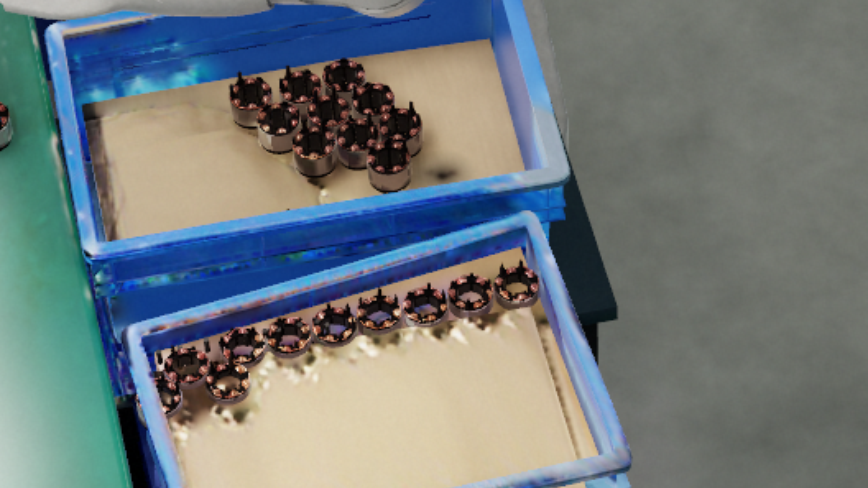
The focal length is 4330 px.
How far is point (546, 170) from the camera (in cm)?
464.7
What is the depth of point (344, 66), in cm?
487.5
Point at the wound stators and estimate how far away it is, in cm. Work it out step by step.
Pixel: (375, 127)
Opposite edges: (228, 97), (423, 137)
Size in the image = √((423 − 228)² + (137 − 97)²) = 199 px
Physical size ≈ 22.8 cm
Distance = focal length × physical size / size in the image = 4330 × 22.8 / 199 = 496.1 cm
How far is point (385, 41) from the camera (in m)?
4.912
